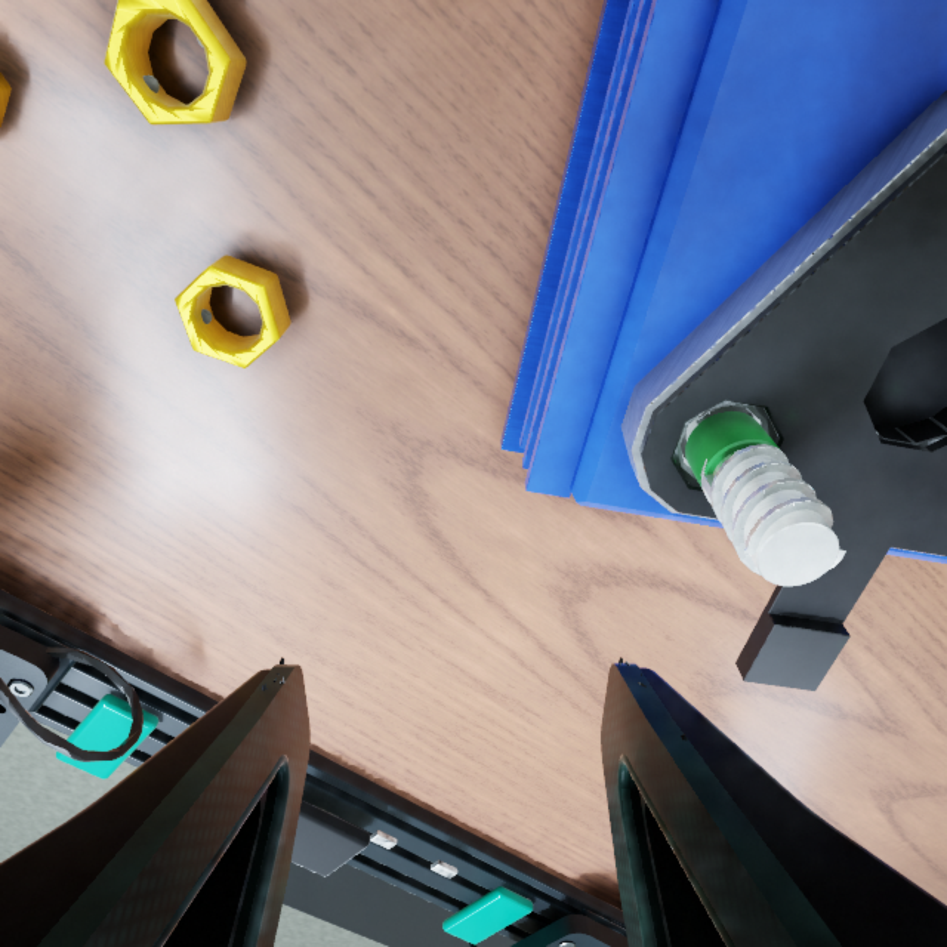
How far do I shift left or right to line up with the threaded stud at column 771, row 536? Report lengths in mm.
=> right by 61
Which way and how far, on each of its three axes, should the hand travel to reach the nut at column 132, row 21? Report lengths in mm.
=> left by 86, up by 97 and forward by 140
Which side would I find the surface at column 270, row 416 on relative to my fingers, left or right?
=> left
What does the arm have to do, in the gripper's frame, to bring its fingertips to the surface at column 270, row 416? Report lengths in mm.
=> left by 73, down by 23 and forward by 163
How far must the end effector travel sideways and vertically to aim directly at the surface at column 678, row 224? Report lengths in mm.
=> right by 52 and up by 52
